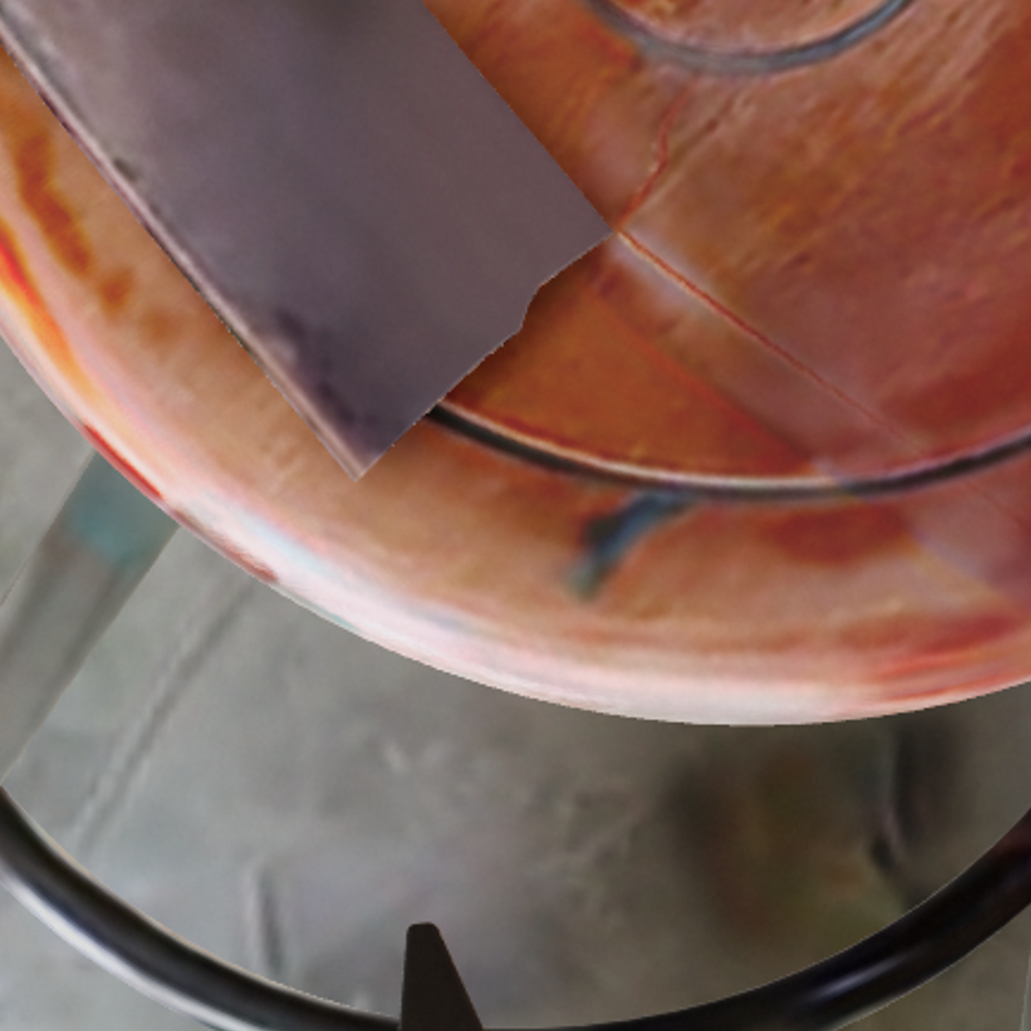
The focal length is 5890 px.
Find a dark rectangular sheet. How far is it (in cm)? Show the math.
Location: (267, 136)
Opposite edges: (152, 235), (431, 12)
Size in the image = √((431 − 152)² + (235 − 12)²) = 357 px
Physical size ≈ 6.8 cm
Depth = focal length × physical size ÷ size in the image = 5890 × 6.8 ÷ 357 = 112.2 cm
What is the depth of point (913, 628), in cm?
108.7
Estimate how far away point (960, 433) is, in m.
1.090
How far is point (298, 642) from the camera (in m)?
1.864
